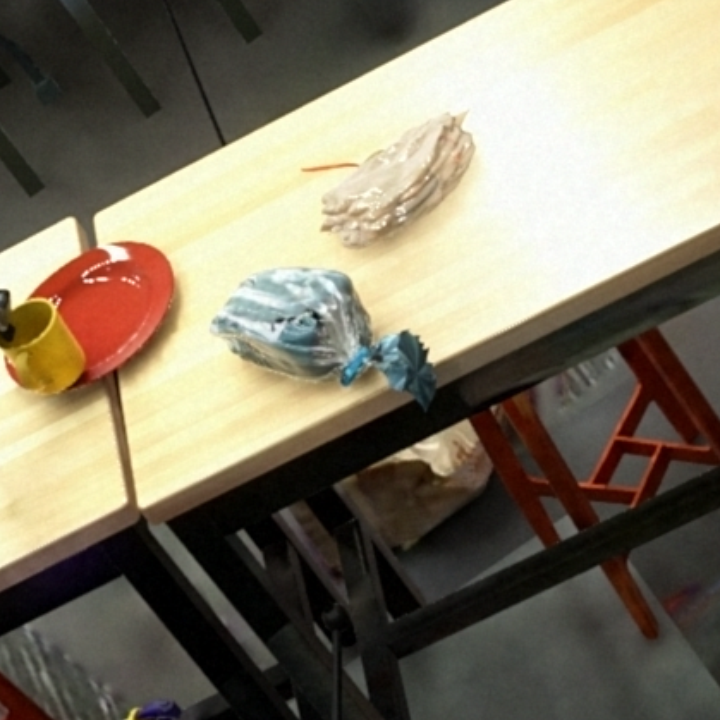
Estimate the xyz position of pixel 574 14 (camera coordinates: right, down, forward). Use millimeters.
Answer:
(281, -452, 4020)

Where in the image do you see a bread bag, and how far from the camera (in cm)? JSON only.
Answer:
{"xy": [301, 310], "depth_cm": 370.2}

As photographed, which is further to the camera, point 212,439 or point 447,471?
point 447,471

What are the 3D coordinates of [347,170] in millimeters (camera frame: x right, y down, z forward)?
(-16, -248, 4027)

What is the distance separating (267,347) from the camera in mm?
3755

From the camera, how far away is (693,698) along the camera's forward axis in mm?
4431

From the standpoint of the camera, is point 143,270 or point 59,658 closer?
point 143,270

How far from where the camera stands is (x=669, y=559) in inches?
182.29

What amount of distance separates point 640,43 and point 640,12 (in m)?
0.061

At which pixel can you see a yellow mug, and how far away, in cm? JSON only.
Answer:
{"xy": [40, 347], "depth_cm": 388.5}

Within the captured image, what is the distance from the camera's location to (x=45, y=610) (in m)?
3.898

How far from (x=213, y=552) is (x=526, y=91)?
0.718m

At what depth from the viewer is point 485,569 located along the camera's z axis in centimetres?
479.5

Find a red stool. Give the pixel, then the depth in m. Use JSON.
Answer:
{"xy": [677, 390], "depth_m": 4.371}

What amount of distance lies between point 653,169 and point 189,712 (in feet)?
3.988

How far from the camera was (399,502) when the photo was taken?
15.759ft

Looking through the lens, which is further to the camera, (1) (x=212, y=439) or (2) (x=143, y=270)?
(2) (x=143, y=270)

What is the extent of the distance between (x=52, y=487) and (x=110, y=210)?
0.500m

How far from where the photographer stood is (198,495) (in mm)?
3774

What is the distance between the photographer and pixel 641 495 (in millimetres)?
4505
